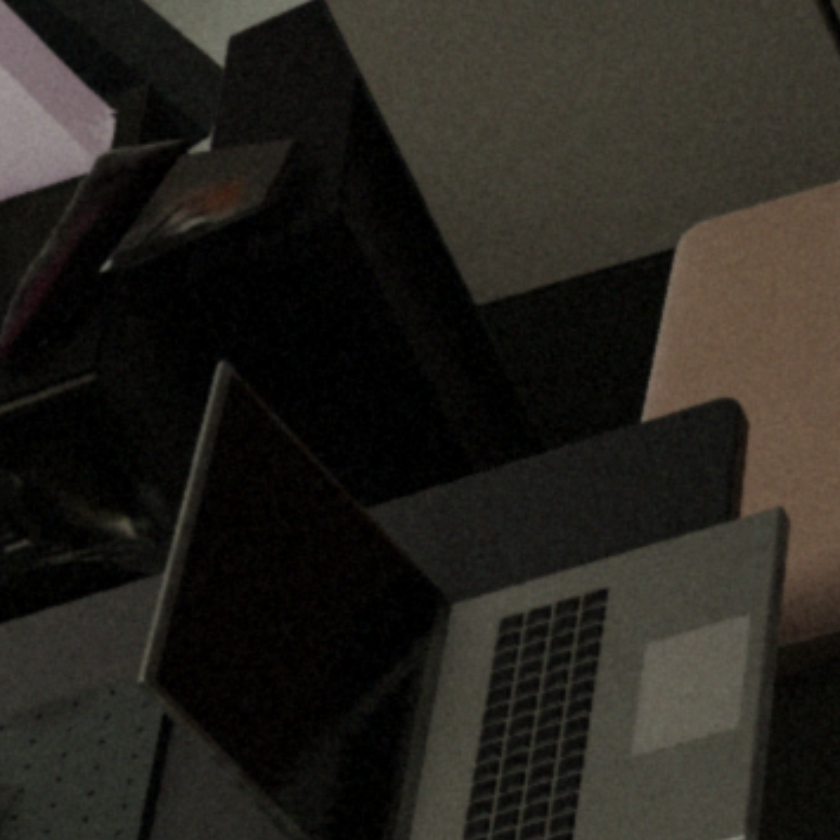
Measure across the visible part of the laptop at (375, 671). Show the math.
True size ≈ 33.8 cm
Edge pixels: (154, 614), (764, 774)
Apparent size = sqrt((764 - 154)^2 + (774 - 614)^2) = 631 px
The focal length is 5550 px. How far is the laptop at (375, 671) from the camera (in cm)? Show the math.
Depth = focal length * true size / apparent size = 5550 * 33.8 / 631 = 297.3 cm
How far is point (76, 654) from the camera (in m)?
3.443
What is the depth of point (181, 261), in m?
4.605
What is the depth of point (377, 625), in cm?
316.6
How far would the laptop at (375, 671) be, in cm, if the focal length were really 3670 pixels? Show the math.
Depth = focal length * true size / apparent size = 3670 * 33.8 / 631 = 196.6 cm
